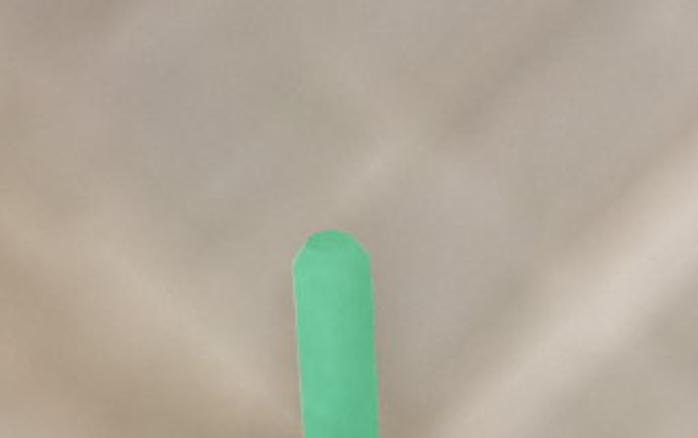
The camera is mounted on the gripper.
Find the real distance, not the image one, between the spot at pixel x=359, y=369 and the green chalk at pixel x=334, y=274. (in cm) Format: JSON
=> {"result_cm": 1.3}
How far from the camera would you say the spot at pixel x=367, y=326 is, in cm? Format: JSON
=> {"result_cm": 10.7}
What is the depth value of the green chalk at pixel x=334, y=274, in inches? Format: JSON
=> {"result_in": 4.0}
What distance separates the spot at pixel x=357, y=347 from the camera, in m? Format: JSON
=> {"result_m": 0.107}
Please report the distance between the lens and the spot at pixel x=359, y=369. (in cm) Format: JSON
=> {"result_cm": 10.8}
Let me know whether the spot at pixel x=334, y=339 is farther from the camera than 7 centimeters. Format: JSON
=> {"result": true}
